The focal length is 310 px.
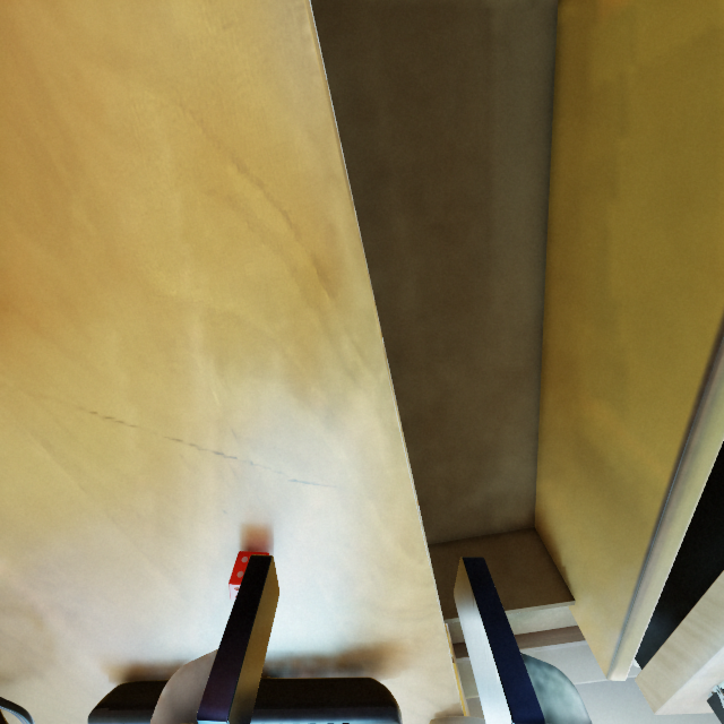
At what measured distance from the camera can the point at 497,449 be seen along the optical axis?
0.42 metres

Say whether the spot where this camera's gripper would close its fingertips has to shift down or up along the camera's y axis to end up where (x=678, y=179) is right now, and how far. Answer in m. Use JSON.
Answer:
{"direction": "up", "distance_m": 0.169}

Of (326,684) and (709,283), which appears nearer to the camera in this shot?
(709,283)

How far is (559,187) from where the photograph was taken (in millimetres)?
267

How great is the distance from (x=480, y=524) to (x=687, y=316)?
42.9 cm

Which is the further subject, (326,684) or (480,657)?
(326,684)

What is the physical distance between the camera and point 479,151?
266mm

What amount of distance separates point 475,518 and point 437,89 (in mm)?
540

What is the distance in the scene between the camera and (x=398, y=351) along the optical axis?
352 millimetres

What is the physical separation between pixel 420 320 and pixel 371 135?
17.3cm

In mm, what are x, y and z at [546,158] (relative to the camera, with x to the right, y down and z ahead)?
(162, -178, 270)

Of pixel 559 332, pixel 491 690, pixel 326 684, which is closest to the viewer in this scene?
pixel 491 690

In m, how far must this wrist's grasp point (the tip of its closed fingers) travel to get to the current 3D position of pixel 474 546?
0.49

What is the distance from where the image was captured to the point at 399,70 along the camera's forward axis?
0.789ft

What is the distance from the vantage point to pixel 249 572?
9.4 cm

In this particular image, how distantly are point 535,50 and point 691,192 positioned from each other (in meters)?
0.17

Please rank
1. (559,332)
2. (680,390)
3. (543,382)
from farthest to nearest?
(543,382)
(559,332)
(680,390)

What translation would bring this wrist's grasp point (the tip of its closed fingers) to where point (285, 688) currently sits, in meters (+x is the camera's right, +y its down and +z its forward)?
(-0.055, 0.161, 0.108)

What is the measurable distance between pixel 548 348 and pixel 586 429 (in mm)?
91

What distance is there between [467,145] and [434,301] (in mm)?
137

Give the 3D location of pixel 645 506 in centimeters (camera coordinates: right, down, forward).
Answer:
(22.6, 11.5, 24.6)

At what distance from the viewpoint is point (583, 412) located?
30.2 cm

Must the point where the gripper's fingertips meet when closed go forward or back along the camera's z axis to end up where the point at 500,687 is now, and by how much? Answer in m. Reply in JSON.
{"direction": "back", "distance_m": 0.038}

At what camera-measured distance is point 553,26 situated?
0.23 meters

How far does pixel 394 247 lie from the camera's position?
0.984 feet

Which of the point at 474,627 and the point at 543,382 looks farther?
the point at 543,382

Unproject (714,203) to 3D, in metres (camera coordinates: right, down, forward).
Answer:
(0.176, -0.079, 0.154)
